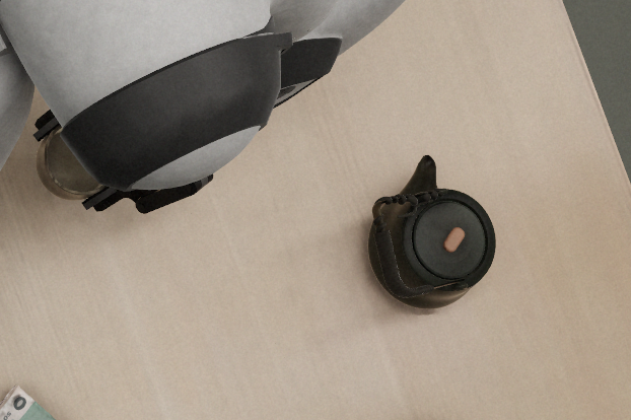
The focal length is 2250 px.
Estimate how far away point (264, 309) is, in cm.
176.3
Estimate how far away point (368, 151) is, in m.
1.812
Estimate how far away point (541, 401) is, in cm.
183.5
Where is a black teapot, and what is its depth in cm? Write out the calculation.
Position in the image: (420, 284)
Edge pixels: (382, 286), (471, 196)
Span in pixels = sqrt((471 - 382)^2 + (286 - 196)^2) = 127 px
Actual span ≈ 9.9 cm
Depth = focal length * actual span / span in pixels = 2250 * 9.9 / 127 = 175.4 cm
